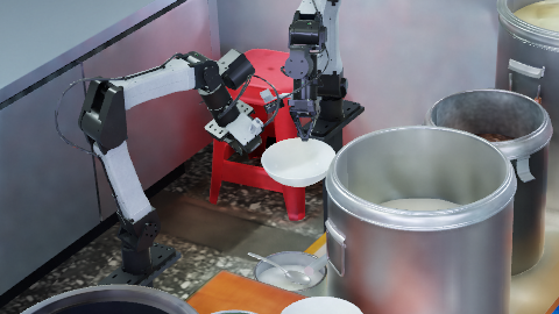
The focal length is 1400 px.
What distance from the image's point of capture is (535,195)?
313.3 cm

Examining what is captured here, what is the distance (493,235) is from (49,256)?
1.772 metres

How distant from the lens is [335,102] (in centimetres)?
361.8

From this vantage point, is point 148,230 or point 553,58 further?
point 553,58

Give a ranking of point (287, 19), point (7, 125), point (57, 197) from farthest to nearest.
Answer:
point (287, 19)
point (57, 197)
point (7, 125)

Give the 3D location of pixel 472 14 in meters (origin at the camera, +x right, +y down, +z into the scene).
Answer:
(0.601, -0.445, 4.382)

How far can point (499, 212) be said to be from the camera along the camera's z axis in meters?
2.787

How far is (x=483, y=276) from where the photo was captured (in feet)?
9.261

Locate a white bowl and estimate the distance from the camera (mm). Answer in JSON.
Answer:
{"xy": [312, 159], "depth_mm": 3314}

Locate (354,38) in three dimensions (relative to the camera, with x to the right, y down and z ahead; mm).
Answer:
(250, -393, 4667)

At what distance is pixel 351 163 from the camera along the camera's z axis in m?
2.997

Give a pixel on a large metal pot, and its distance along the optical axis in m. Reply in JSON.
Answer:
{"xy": [405, 220], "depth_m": 2.724}

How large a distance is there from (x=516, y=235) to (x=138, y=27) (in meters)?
1.610

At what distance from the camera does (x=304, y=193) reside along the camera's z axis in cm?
464.3

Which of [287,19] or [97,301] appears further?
[287,19]

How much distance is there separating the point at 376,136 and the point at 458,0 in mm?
1477

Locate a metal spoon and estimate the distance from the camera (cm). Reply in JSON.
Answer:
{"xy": [292, 277], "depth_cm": 310.5}

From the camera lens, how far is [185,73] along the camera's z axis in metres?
2.921

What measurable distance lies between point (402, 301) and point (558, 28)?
970 millimetres

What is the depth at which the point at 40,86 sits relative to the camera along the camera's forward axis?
156.05 inches
